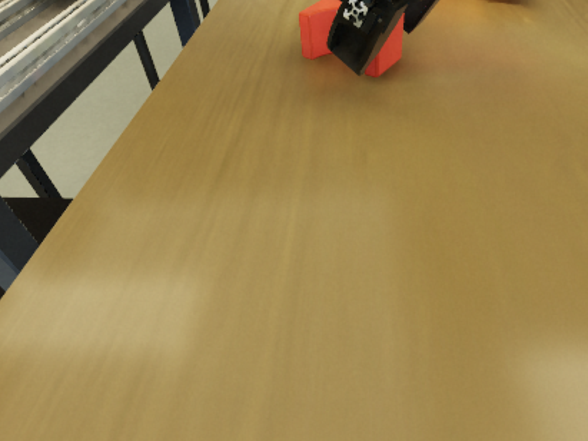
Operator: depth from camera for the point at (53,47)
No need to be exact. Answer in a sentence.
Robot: The z-distance from the camera to the point at (53,47) is 34 cm.
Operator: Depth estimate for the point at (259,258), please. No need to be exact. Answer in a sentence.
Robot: Relative to the camera, the point at (259,258) sits at a depth of 16 cm.
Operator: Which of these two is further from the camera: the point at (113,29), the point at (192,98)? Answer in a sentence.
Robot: Between the point at (113,29) and the point at (192,98), the greater distance from the camera belongs to the point at (113,29).
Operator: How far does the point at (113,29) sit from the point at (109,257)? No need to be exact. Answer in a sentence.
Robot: The Euclidean distance from the point at (109,257) to the point at (113,29) measures 30 cm.
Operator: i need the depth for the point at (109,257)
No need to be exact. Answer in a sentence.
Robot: By my estimate, the point at (109,257) is 17 cm from the camera.
